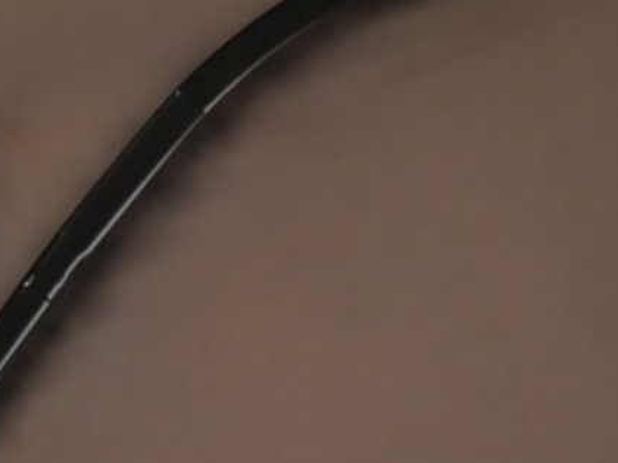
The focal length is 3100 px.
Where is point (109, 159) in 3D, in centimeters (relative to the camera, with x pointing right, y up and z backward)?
(-2.7, 1.0, -42.1)

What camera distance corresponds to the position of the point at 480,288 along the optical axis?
419 mm

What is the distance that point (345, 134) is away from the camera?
1.404 ft

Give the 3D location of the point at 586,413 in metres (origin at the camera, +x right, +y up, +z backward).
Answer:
(0.037, -0.024, -0.413)

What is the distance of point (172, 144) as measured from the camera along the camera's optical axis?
420mm

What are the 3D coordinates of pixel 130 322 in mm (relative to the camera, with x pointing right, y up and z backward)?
(-24, -12, -410)

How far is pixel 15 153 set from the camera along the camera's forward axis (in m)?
0.42

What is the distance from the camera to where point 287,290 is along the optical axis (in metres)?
0.41

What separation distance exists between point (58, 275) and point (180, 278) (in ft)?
0.06

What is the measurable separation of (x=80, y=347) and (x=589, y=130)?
80 millimetres

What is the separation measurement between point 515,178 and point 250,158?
3.7cm

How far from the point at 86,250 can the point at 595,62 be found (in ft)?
0.26

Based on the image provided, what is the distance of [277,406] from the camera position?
40.7 centimetres

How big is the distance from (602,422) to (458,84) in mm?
54

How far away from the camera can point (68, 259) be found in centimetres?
40.9

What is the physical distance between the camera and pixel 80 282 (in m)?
0.41

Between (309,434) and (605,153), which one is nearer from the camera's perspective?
(309,434)

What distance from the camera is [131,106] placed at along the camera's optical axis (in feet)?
1.40

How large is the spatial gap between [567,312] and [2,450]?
7.9 centimetres
